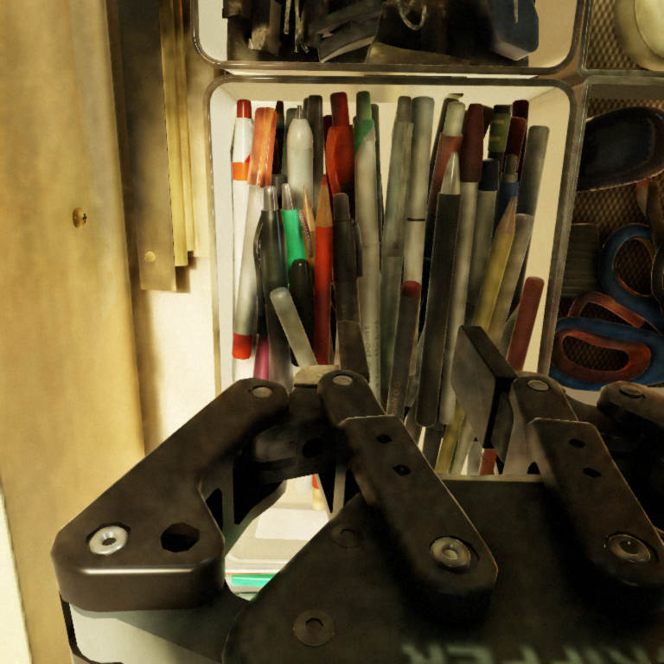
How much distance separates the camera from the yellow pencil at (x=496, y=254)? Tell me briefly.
241 millimeters or so.

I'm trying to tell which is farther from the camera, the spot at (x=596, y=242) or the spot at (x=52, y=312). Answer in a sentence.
The spot at (x=596, y=242) sits farther back.

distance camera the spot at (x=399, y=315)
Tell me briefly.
Around 233 millimeters.

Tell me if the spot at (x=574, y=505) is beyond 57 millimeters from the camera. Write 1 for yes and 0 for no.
1

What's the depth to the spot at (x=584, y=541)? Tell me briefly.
Estimated at 76 millimeters.

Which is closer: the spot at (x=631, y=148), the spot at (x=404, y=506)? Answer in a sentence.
The spot at (x=404, y=506) is closer.

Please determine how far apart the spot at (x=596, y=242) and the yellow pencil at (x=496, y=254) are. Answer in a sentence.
That's roughly 69 millimeters.

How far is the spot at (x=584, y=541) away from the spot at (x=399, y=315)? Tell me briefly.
About 162 millimeters, straight-line.

